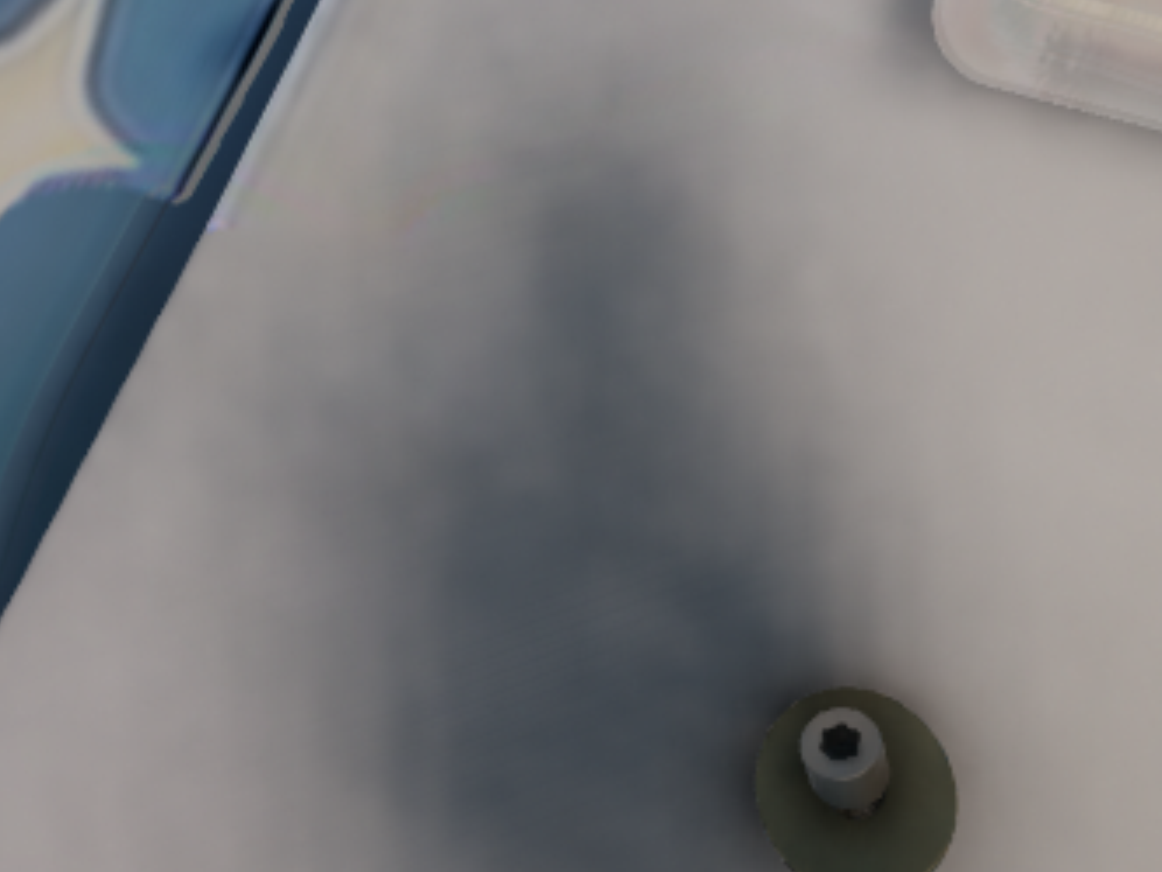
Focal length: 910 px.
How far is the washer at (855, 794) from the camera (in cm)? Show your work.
Actual size ≈ 3.2 cm
Edges: (787, 862), (925, 725)
Apparent size = √((925 − 787)² + (862 − 725)²) = 194 px
Depth = focal length × actual size ÷ apparent size = 910 × 3.2 ÷ 194 = 15.0 cm
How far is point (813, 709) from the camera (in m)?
0.159
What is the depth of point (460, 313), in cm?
16.9
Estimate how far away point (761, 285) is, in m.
0.166
